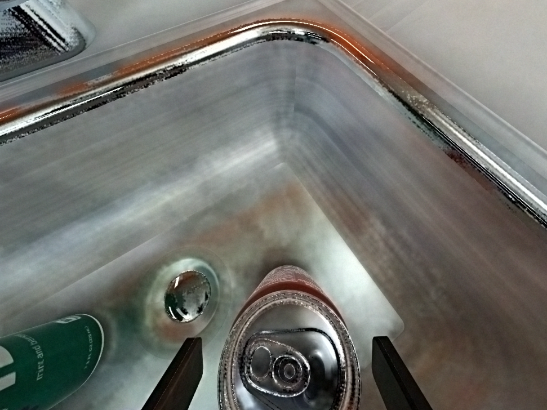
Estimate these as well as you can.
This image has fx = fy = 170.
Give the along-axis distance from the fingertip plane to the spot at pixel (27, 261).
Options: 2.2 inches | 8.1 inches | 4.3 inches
2.2 inches
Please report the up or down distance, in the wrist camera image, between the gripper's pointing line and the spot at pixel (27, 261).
0.4 inches up
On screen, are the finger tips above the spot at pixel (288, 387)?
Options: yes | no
yes
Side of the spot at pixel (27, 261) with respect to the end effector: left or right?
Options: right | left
left
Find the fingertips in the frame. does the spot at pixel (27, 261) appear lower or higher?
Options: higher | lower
higher
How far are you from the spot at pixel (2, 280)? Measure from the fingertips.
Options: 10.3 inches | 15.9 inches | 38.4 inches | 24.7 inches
10.3 inches
